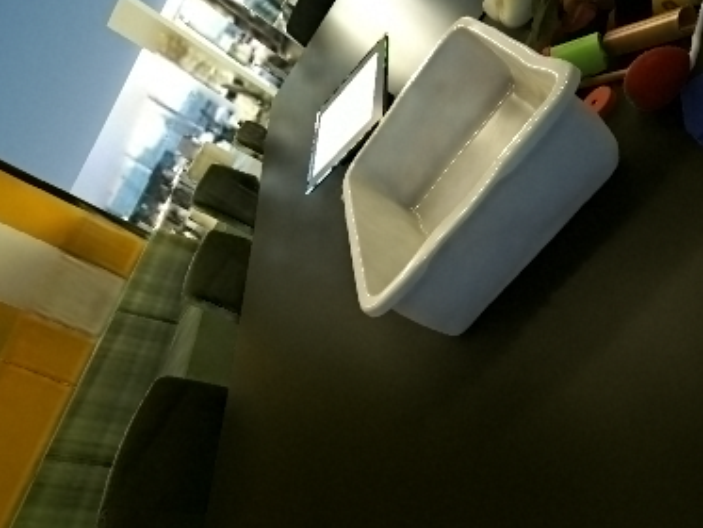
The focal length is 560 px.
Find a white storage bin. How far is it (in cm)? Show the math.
Pixel: (528, 155)
Endpoints: (367, 314), (561, 60)
Size in pixels = sqrt((561 - 367)^2 + (314 - 60)^2) = 320 px
Actual size ≈ 25.6 cm
Distance = focal length * actual size / size in pixels = 560 * 25.6 / 320 = 44.8 cm
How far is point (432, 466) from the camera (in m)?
0.491
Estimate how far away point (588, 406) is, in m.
0.383
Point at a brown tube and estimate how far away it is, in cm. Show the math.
Pixel: (666, 27)
Endpoints: (603, 48), (697, 17)
Size in pixels = sqrt((697 - 603)^2 + (48 - 17)^2) = 99 px
Actual size ≈ 8.8 cm
Distance = focal length * actual size / size in pixels = 560 * 8.8 / 99 = 49.8 cm
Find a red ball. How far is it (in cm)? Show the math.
Pixel: (649, 78)
Endpoints: (638, 56), (676, 95)
Size in pixels = sqrt((676 - 638)^2 + (95 - 56)^2) = 54 px
Actual size ≈ 4.3 cm
Distance = focal length * actual size / size in pixels = 560 * 4.3 / 54 = 44.6 cm
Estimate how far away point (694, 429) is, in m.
0.316
